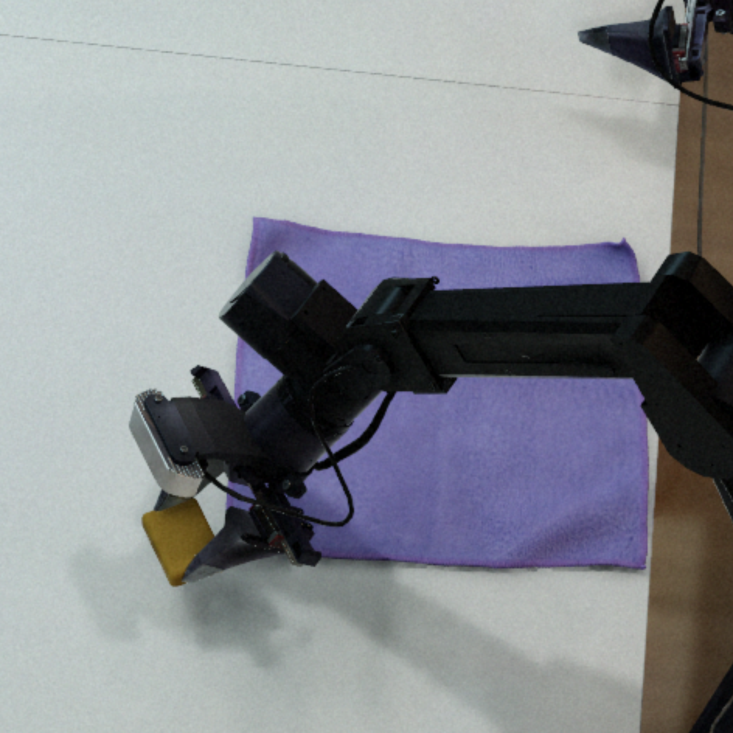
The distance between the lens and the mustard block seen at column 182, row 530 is 2.39 m.
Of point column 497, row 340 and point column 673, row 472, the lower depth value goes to point column 497, row 340.
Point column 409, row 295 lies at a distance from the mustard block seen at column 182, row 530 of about 0.27 m.
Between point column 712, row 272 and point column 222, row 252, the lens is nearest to point column 712, row 272.
